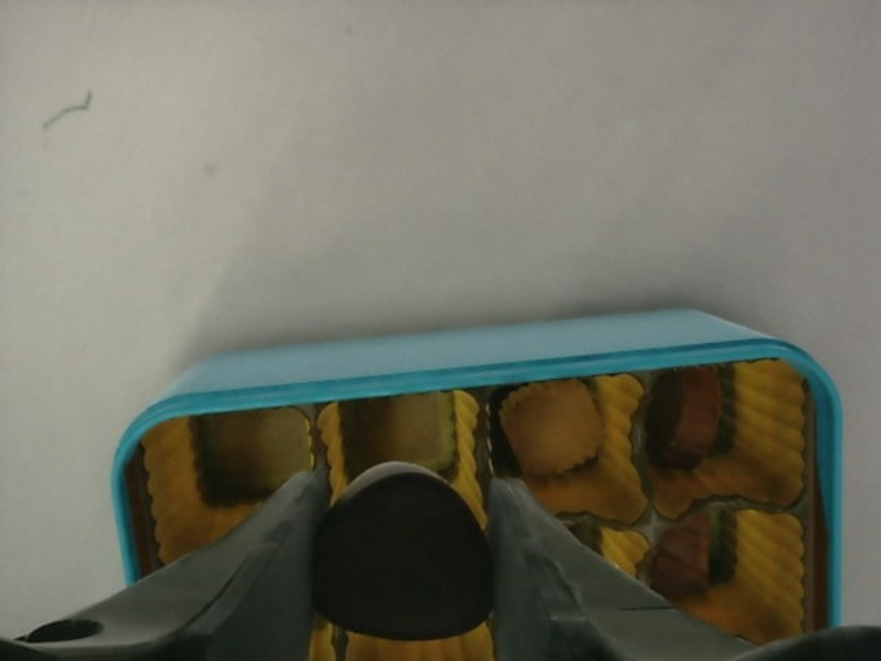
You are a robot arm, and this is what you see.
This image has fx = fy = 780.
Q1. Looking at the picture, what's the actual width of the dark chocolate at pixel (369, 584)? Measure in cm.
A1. Somewhere near 3.1 centimetres.

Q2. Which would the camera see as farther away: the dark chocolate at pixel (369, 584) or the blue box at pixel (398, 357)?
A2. Farther: the blue box

